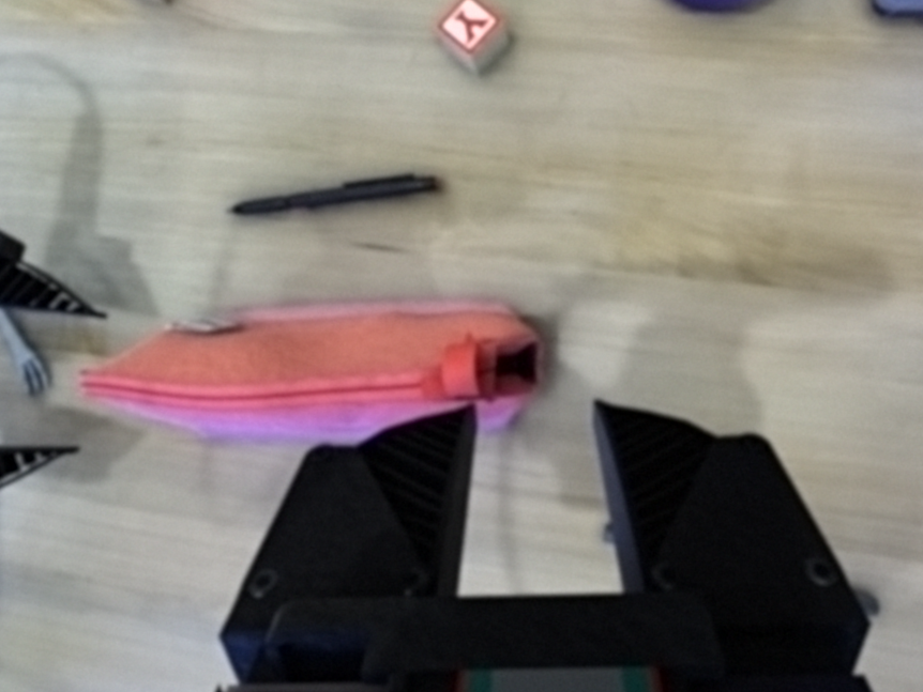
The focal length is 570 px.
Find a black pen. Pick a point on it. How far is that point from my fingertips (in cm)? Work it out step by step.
Where the fingertips would meet: pixel (534, 394), depth ≈ 19.8 cm
Black pen: pixel (246, 208), depth ≈ 35.5 cm
Ahead = object depth - fingertip depth = 35.5 - 19.8 = 15.7 cm
Right of the fingertips ≈ -17.6 cm
Down from the fingertips ≈ -8.3 cm
Total distance = √(ahead² + right² + down²) = √(15.7² + (-17.6)² + (-8.3)²) = 25.0 cm
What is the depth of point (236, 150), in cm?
37.1
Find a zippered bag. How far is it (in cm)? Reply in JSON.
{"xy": [494, 358], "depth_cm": 26.0}
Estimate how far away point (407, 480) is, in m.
0.143
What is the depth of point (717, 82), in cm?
33.5
